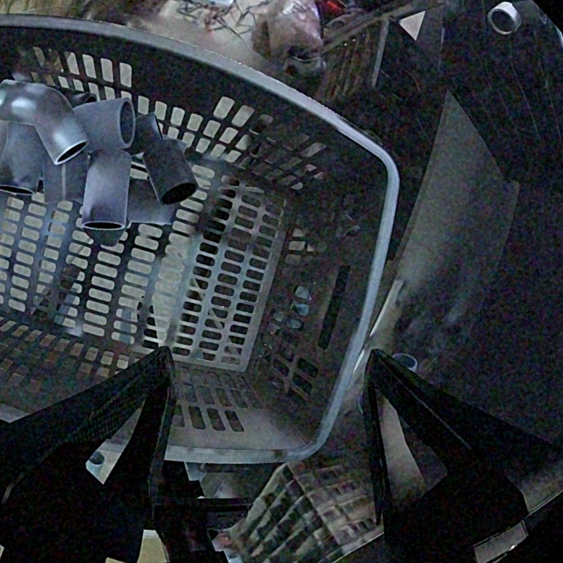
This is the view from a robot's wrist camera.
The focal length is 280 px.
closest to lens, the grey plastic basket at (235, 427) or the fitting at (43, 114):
The fitting.
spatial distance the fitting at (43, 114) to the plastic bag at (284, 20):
996mm.
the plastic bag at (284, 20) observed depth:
683mm.
